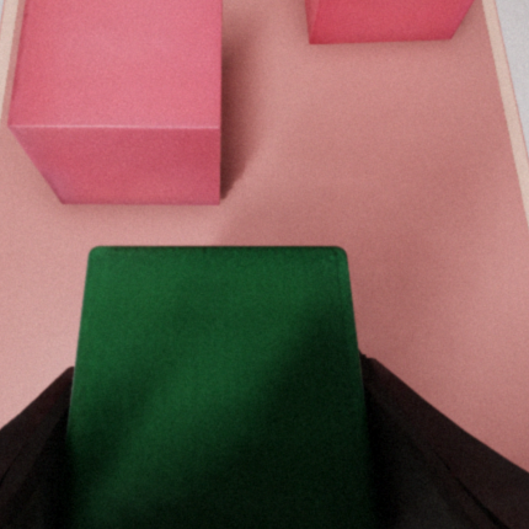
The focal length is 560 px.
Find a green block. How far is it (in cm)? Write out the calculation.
Location: (164, 358)
Edge pixels: (70, 397), (363, 397)
Span in the image = 363 - 70 = 293 px
Physical span ≈ 4.8 cm
Distance from the camera = focal length · physical span / span in the image = 560 · 4.8 / 293 = 9.2 cm
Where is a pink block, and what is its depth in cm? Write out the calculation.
Location: (92, 119)
Edge pixels: (13, 80), (221, 83)
Span in the image = √((221 - 13)² + (83 - 80)²) = 208 px
Physical span ≈ 5.9 cm
Distance from the camera = focal length · physical span / span in the image = 560 · 5.9 / 208 = 15.9 cm
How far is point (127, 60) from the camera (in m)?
0.16
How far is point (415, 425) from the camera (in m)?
0.09
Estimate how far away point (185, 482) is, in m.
0.09
